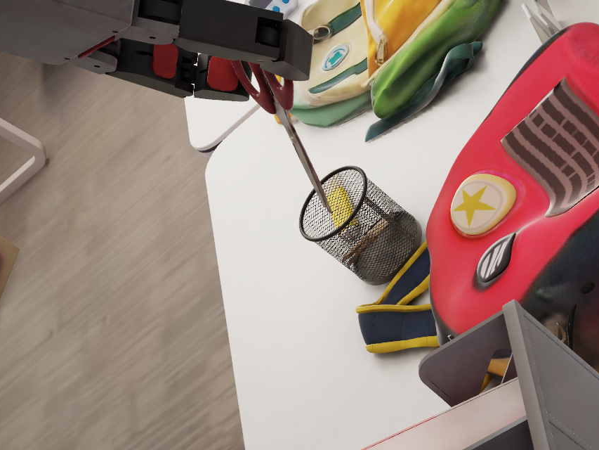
(1) Which object lies further away from the lens, the spot at pixel 545,218 or the large red scissors seen at 276,102?
Solution: The large red scissors seen at 276,102
(2) Is the black mesh pen holder seen at 380,269 at a shallower depth than the spot at pixel 277,203?
Solution: Yep
(3) Depth to the spot at pixel 246,157, please. In cm, please. A rough figure will do. Don't use digits.
Solution: One hundred sixty-five centimetres
(4) Which sits in front relative to the camera, the spot at pixel 445,254 or the spot at pixel 371,133?
Solution: The spot at pixel 445,254
(5) What is the direct line distance between the large red scissors seen at 276,102 and the spot at pixel 445,254? In cm, please. A rough figure will do. Don't use digits.
Solution: Twenty-two centimetres
(6) how far apart the black mesh pen holder seen at 380,269 and the spot at pixel 498,60
In cm, please. A rough figure will do. Don't use digits.
Solution: Twenty-eight centimetres
(7) i need the depth for the spot at pixel 310,434
In cm, please. A rough figure will do. Don't use digits.
Solution: One hundred twenty-five centimetres
